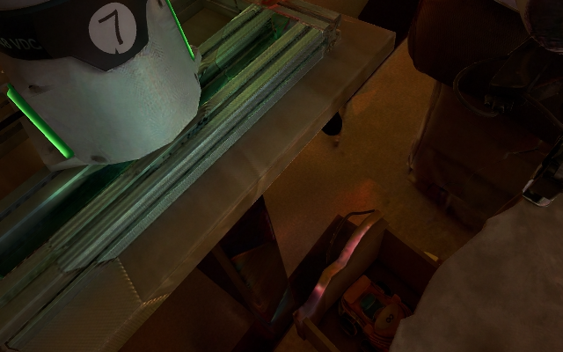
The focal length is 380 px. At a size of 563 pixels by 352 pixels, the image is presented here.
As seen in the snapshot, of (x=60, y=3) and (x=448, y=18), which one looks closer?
(x=60, y=3)

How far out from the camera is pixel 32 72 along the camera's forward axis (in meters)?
0.271

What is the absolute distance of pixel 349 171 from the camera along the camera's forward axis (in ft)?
4.089

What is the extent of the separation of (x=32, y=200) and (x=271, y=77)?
256 millimetres

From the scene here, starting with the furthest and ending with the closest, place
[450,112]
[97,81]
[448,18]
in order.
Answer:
[450,112], [448,18], [97,81]

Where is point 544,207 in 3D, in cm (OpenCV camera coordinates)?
(34.4, 4.1, 49.8)

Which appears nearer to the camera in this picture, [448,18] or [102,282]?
[102,282]

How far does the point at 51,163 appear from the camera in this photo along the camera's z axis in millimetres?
334

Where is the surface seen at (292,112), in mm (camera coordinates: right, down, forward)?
(12, -72, 427)

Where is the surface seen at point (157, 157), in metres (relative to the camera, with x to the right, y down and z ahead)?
(-0.117, -0.017, 0.358)

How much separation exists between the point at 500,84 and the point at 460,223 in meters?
0.841

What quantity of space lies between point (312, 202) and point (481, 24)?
73.6 cm

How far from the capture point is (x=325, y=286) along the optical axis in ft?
1.691

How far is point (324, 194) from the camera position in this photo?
1206 mm

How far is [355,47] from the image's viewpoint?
478 millimetres

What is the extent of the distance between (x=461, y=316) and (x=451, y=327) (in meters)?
0.018

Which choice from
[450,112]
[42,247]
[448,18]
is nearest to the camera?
[42,247]

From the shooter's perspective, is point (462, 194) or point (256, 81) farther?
point (462, 194)

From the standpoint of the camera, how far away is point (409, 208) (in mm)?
1151

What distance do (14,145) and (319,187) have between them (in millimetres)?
901

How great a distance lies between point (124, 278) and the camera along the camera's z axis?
0.335 m

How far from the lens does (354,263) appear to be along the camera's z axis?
21.84 inches

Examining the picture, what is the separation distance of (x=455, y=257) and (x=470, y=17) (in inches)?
13.94
